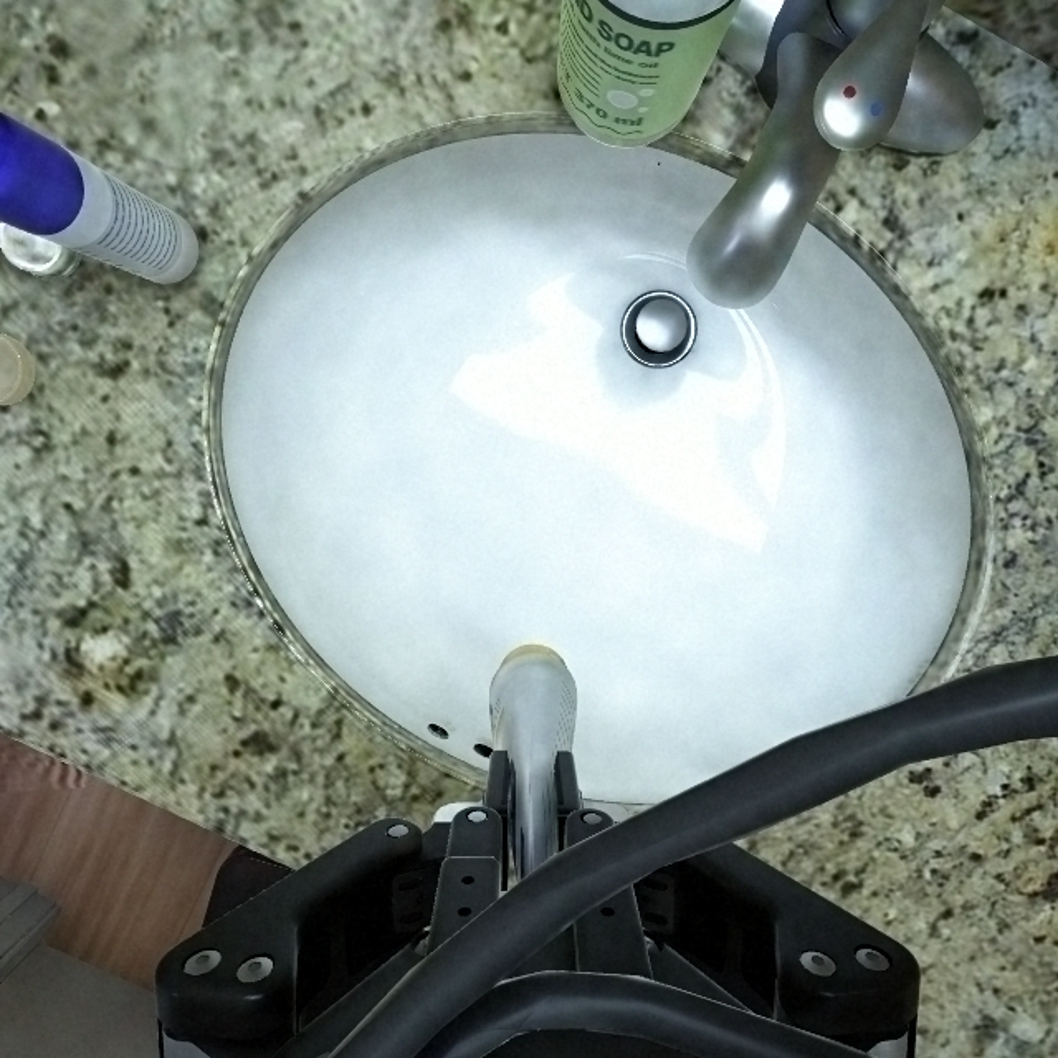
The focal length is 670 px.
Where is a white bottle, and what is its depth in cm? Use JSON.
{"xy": [131, 237], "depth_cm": 28.4}
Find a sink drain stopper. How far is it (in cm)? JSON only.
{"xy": [658, 329], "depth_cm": 48.3}
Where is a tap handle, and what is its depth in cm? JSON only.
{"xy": [853, 106], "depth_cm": 21.1}
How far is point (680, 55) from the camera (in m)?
0.249
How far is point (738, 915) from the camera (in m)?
0.134
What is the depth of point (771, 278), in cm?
27.3
